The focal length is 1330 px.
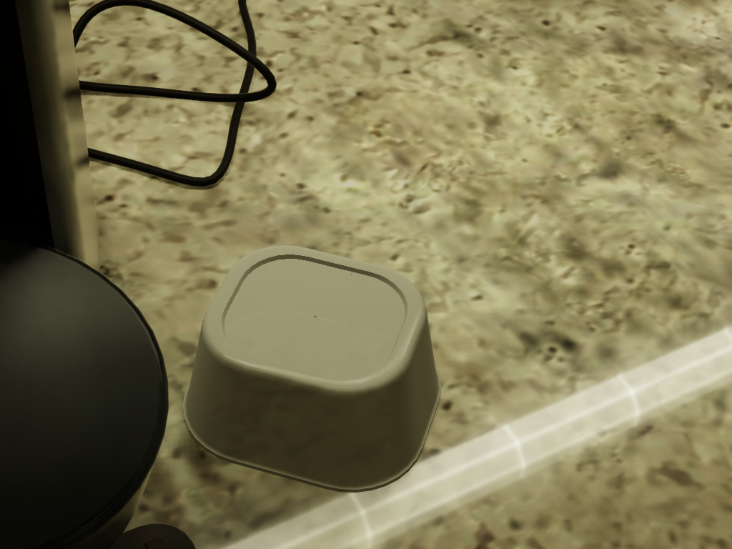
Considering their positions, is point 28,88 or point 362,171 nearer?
point 28,88

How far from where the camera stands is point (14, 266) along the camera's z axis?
0.397m

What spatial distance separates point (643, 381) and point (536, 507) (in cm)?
7.6

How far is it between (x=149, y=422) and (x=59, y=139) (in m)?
0.091

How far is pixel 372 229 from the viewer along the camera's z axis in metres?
0.567

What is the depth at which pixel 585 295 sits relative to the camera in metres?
0.544

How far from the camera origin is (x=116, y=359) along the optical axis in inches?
15.02

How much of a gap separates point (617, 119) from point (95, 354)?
331mm

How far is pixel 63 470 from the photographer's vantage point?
0.356 meters

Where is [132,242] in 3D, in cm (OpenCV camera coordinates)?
(-9.8, -1.3, 55.5)

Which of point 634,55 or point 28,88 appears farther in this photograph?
point 634,55

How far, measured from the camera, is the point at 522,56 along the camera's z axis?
662 millimetres

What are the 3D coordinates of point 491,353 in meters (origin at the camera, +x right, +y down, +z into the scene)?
(0.049, 0.031, 0.519)

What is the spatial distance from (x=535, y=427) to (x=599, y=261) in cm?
9.7

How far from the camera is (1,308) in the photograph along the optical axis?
1.268ft

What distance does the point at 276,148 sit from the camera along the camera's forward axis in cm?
60.3

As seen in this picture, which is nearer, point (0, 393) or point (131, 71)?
point (0, 393)
